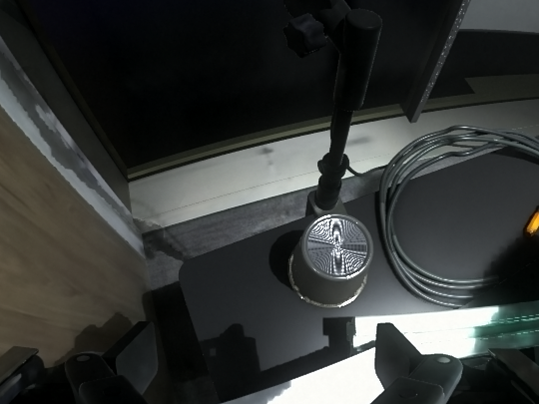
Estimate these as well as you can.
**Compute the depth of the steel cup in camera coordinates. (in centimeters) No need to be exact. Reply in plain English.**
That's 26 centimeters.

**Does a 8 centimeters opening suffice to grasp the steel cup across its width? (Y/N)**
Y

